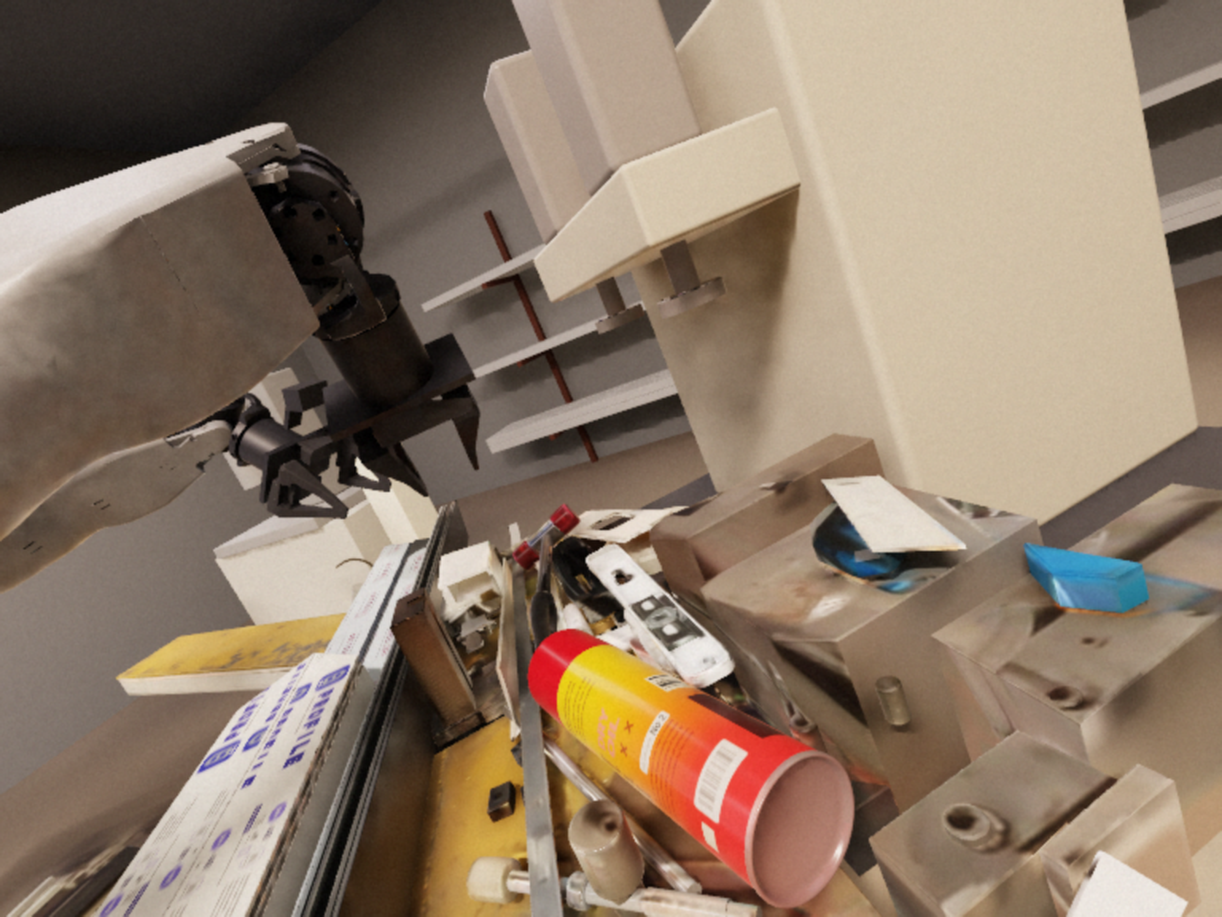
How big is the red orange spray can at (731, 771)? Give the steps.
Actual size ≈ 18.5 cm
Endpoints: (589, 648), (839, 864)
Size in pixels = sqrt((839 - 589)^2 + (864 - 648)^2) = 330 px
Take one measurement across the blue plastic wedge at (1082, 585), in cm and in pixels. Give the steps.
Actual size ≈ 2.5 cm
Endpoints: (1079, 607), (1089, 554)
Size in pixels = sqrt((1089 - 1079)^2 + (607 - 554)^2) = 54 px
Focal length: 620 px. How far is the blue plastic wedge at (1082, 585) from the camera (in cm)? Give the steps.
Depth = focal length * actual size / size in pixels = 620 * 2.5 / 54 = 28.7 cm
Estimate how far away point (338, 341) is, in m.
0.383
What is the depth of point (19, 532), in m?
0.651
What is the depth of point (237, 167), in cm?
28.9
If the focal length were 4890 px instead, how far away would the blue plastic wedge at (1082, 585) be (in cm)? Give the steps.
Depth = focal length * actual size / size in pixels = 4890 * 2.5 / 54 = 226.4 cm
